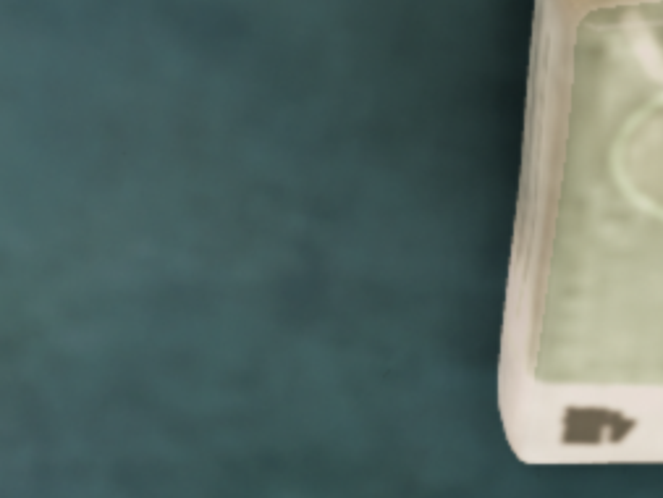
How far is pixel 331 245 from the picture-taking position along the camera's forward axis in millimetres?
256

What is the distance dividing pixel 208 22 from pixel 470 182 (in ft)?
0.154

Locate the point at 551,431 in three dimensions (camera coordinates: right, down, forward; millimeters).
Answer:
(31, 26, 245)

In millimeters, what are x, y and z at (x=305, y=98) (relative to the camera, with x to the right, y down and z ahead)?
(-4, -22, 243)

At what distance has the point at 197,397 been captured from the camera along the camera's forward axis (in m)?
0.270

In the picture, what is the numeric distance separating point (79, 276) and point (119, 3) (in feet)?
0.153

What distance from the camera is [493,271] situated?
26.0 cm

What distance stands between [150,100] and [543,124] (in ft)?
0.188

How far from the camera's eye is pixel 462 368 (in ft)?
0.881

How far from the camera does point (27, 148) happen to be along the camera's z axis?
246 millimetres

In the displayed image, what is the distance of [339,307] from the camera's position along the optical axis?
0.860ft

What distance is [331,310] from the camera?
26.2 cm

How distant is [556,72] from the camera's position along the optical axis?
0.220m

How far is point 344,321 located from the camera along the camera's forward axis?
0.263 metres

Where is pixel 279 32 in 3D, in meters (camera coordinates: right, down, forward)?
(-0.008, -0.031, 0.238)
